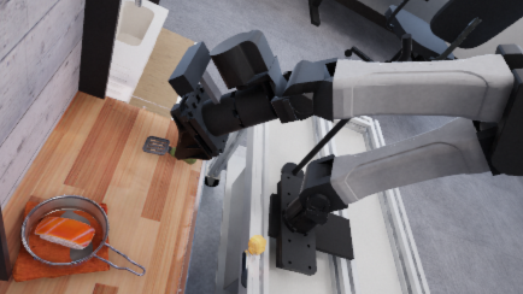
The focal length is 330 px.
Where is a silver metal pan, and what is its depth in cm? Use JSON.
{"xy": [68, 203], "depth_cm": 46.1}
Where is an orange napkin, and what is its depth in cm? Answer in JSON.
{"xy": [23, 272], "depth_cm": 40.2}
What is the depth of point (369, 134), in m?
1.029
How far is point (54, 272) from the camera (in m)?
0.417
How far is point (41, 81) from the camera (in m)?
0.418
